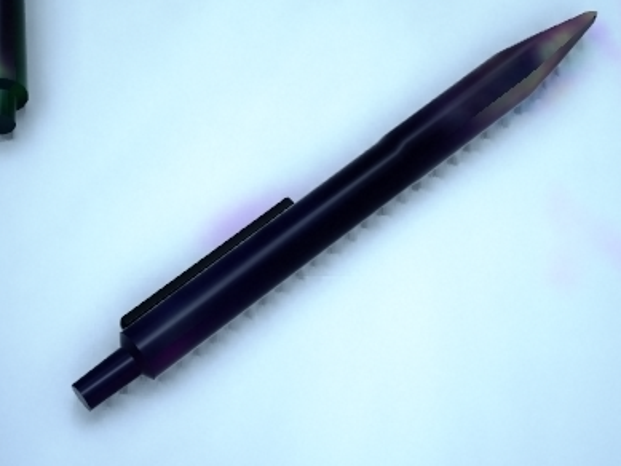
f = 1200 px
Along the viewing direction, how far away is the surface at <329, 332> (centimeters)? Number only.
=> 20.2
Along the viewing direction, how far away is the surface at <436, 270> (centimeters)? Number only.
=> 20.9
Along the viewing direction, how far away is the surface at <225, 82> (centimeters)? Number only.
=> 23.0
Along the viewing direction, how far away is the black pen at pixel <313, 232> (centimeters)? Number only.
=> 20.2
